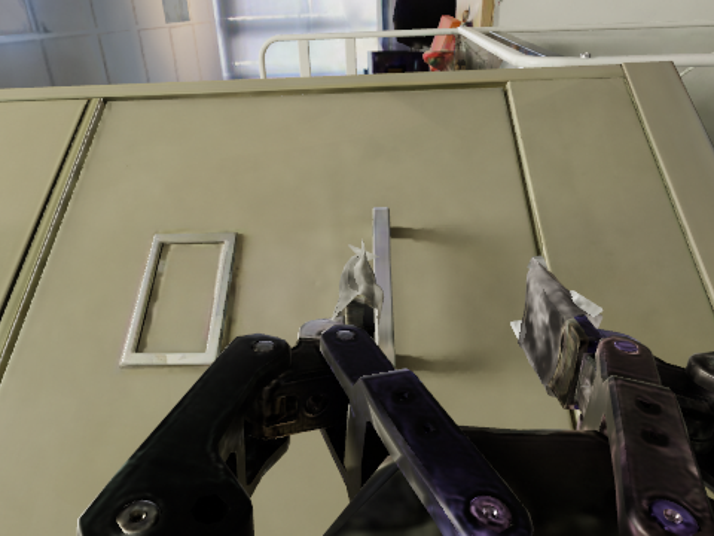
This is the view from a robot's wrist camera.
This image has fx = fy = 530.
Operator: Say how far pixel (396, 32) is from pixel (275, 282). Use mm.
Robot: approx. 916 millimetres
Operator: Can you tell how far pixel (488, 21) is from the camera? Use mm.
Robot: approx. 1147 millimetres
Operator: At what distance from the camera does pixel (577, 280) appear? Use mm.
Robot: approx. 303 millimetres
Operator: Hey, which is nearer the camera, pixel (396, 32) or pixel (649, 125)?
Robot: pixel (649, 125)
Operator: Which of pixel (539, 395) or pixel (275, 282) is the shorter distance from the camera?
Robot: pixel (539, 395)
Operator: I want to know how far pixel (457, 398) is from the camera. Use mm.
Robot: approx. 274 millimetres
